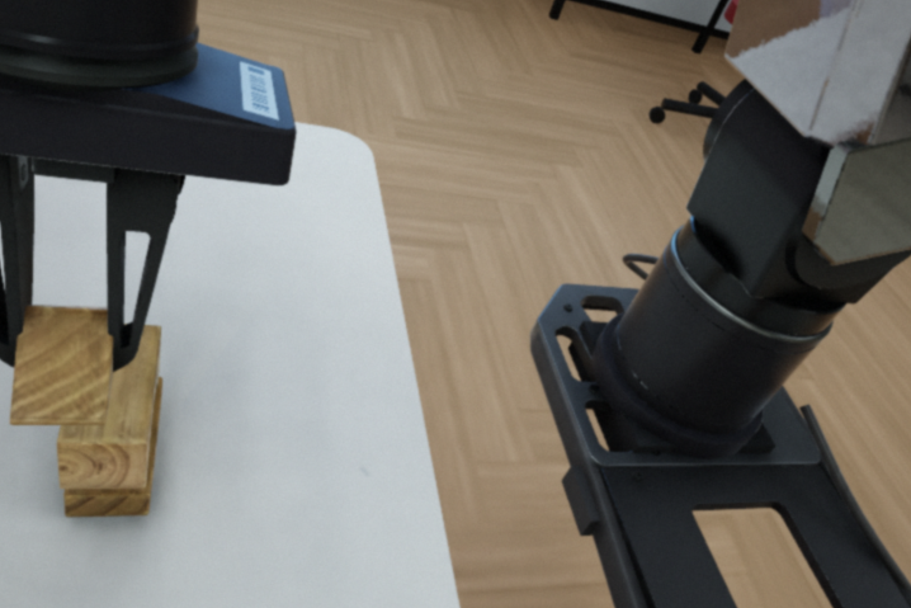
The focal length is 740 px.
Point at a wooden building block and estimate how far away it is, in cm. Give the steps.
Location: (67, 342)
Edges: (60, 424), (64, 306)
Size in pixels = sqrt((64 - 60)**2 + (424 - 306)**2) = 118 px
True size ~ 3.4 cm
Depth = focal length * true size / size in pixels = 740 * 3.4 / 118 = 21.3 cm
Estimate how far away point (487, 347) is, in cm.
155.3
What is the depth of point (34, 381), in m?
0.212
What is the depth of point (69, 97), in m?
0.164
